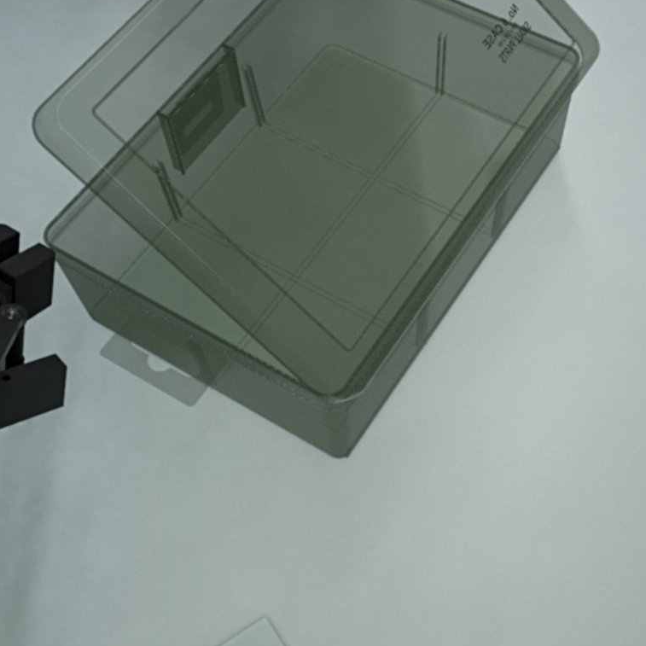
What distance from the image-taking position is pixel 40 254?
335 millimetres

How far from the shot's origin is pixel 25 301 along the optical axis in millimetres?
334

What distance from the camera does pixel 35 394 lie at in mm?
303

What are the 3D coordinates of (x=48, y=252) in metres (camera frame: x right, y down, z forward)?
(-0.077, -0.020, 0.336)

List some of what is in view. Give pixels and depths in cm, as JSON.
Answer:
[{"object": "clear plastic box", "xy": [352, 78], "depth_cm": 34.4}]

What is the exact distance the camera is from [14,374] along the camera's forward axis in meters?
0.298

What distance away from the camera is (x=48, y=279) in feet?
1.111

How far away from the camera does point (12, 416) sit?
30.2 centimetres

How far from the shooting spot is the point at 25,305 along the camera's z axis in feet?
1.099

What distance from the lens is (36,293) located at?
337 millimetres

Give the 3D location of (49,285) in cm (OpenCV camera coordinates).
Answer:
(-7.7, -1.1, 34.1)
